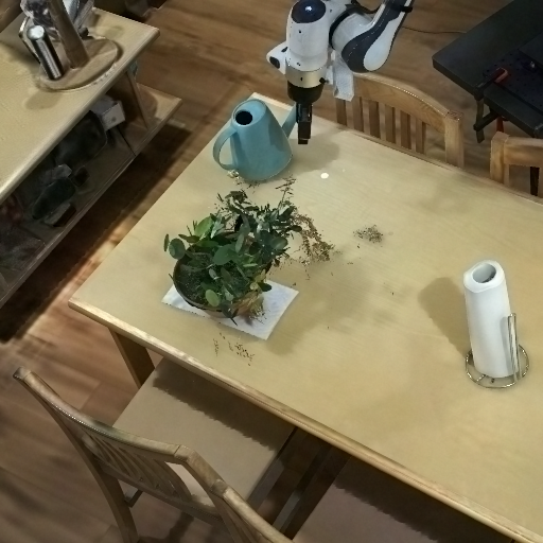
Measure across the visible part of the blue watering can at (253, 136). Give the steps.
Physical size ≈ 19.7 cm
Opposite edges: (249, 180), (258, 99)
Apparent size = √((258 − 249)² + (180 − 99)²) = 81 px
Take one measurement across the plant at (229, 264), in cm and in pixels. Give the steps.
Physical size ≈ 31.4 cm
Opposite edges: (183, 299), (298, 212)
Apparent size = √((298 − 183)² + (299 − 212)²) = 144 px
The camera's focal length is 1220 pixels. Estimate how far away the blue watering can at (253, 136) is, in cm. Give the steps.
Depth = focal length × physical size ÷ apparent size = 1220 × 19.7 ÷ 81 = 296.7 cm
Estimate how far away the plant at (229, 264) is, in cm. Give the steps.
Depth = focal length × physical size ÷ apparent size = 1220 × 31.4 ÷ 144 = 266.0 cm
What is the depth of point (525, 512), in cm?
230.6
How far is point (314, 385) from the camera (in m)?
2.567
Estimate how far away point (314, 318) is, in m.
2.673
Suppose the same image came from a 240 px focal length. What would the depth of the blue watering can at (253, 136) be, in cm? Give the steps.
Depth = focal length × physical size ÷ apparent size = 240 × 19.7 ÷ 81 = 58.4 cm
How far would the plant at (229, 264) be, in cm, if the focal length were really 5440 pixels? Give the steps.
Depth = focal length × physical size ÷ apparent size = 5440 × 31.4 ÷ 144 = 1186.2 cm
